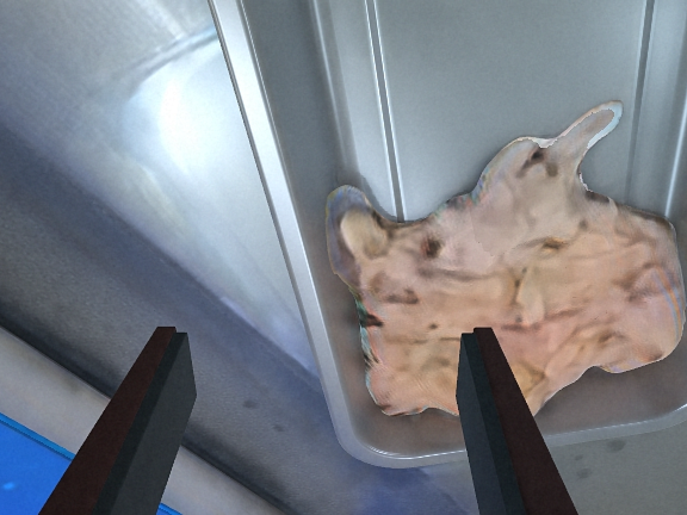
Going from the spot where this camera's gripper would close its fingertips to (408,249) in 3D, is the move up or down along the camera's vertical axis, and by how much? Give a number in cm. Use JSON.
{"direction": "up", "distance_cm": 2.6}

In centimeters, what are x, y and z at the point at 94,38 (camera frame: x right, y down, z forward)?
(-10.0, -8.8, 25.7)

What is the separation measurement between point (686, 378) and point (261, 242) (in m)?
0.243

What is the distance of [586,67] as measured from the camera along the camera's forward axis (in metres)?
0.267

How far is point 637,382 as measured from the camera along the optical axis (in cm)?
36.3

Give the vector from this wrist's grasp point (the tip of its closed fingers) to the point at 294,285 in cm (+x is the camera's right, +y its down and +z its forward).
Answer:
(-1.7, -1.0, 11.9)

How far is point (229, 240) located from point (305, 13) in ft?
0.395

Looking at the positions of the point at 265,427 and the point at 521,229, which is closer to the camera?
the point at 521,229

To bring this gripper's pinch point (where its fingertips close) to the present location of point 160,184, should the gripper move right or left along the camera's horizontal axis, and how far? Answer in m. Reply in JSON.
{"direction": "left", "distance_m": 0.081}

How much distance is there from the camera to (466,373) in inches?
5.46

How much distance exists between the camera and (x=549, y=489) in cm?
10.4

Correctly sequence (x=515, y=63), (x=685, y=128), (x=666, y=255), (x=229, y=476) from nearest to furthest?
(x=515, y=63)
(x=685, y=128)
(x=666, y=255)
(x=229, y=476)

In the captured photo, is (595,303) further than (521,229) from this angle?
Yes

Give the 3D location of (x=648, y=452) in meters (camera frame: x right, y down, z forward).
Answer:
(0.217, 0.139, 0.446)

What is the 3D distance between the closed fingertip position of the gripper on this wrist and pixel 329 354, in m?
0.148

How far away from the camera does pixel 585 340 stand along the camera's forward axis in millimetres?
339

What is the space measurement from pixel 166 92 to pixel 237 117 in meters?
0.031

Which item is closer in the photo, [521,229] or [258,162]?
[258,162]

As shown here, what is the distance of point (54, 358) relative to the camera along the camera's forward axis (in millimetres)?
365

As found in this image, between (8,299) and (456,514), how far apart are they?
0.347 metres

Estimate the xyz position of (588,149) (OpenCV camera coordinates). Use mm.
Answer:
(113, -50, 291)

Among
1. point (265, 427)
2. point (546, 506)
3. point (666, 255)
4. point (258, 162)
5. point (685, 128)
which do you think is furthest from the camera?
point (265, 427)

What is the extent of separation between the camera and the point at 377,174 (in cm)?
29.6

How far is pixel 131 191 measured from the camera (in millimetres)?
300

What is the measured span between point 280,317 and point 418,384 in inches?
3.32

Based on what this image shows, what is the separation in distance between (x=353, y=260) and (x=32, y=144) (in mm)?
152

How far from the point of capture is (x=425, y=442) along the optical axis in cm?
36.3
